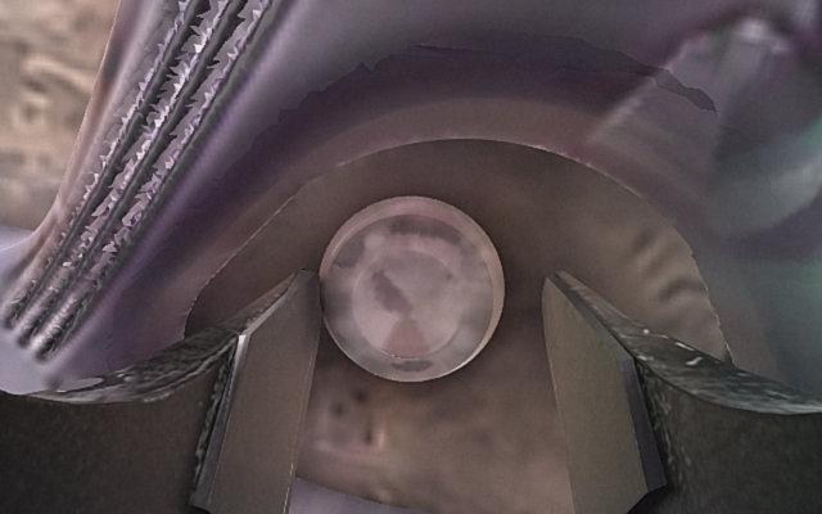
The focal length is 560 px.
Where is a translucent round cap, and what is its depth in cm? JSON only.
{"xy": [424, 280], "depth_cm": 13.2}
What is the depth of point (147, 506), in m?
0.068
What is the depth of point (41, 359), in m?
0.125
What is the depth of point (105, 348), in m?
0.125
